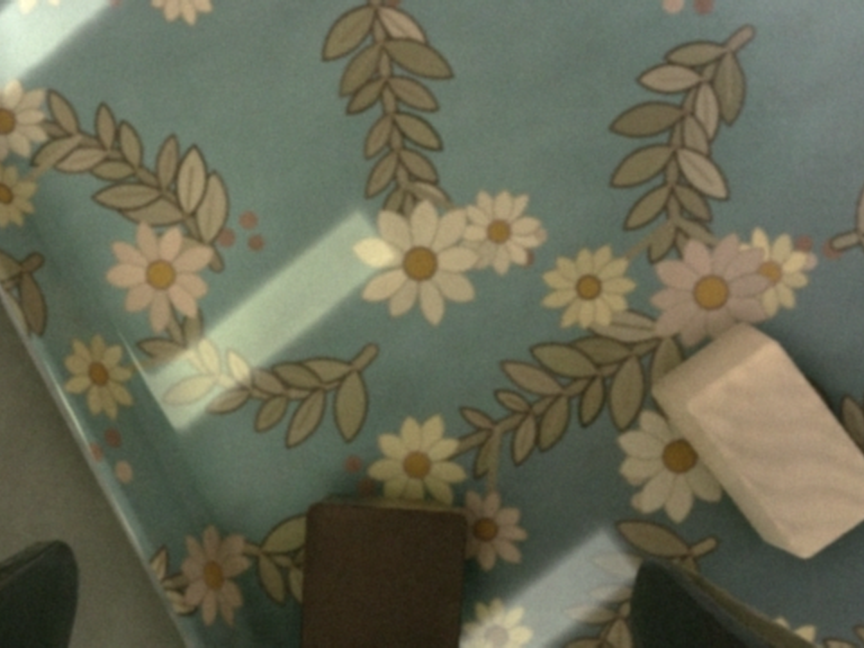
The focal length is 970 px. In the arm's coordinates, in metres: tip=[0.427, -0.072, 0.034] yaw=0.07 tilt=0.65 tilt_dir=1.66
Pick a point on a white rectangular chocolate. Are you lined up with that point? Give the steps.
White rectangular chocolate: pixel (800, 476)
Going straight down, the gripper lands at: (357, 478)
Error right in the image ≈ 0.073 m
Error up in the image ≈ 0.007 m
Image right, in the arm's axes = (cos(yaw), sin(yaw)) = (cos(0.07), sin(0.07)) = (0.998, 0.070)
Image up, in the arm's axes = (-sin(yaw), cos(yaw)) = (-0.070, 0.998)
Move = error right * image right + error up * image up = 0.073 * (0.998, 0.070) + 0.007 * (-0.070, 0.998) = (0.072, 0.012) m
Goal = tip + move = (0.427, -0.072) + (0.072, 0.012) = (0.499, -0.060) m
Distance to move = sqrt(0.072^2 + 0.012^2) = 0.073 m
Lined up (within 0.02 m)? 0.073 >= 0.02, so no
